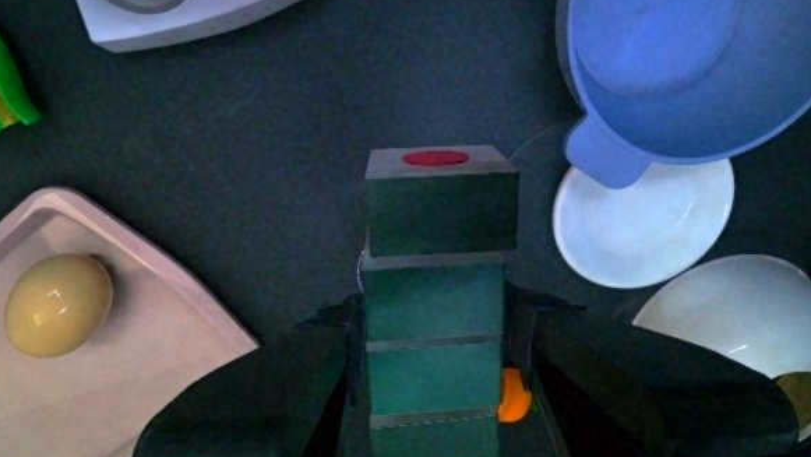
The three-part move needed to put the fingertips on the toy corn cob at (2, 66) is 172 millimeters left, 48 millimeters up and 111 millimeters forward.
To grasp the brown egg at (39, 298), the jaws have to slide left.
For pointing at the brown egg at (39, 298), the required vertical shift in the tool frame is down.
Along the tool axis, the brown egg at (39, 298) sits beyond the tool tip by 89 millimeters.
